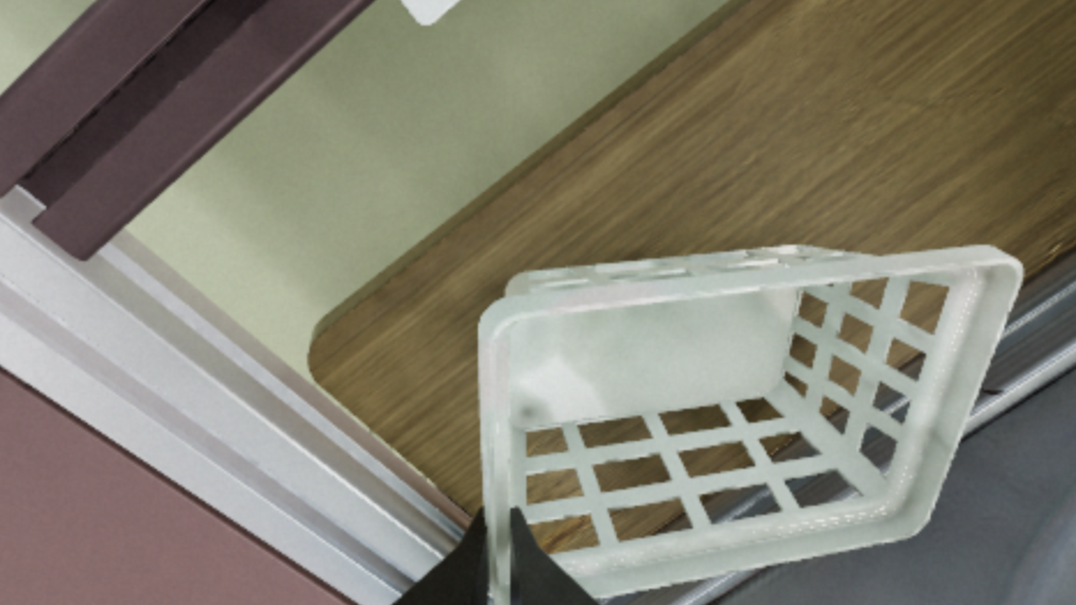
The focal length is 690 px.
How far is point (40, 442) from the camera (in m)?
0.392
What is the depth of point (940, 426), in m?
0.218
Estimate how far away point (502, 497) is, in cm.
19.4
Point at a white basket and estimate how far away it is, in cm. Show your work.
Location: (677, 312)
Edge pixels: (738, 252), (770, 565)
Size in pixels = sqrt((770 - 738)^2 + (565 - 252)^2) = 315 px
True size ≈ 10.1 cm
Distance from the camera = focal length * true size / size in pixels = 690 * 10.1 / 315 = 22.1 cm
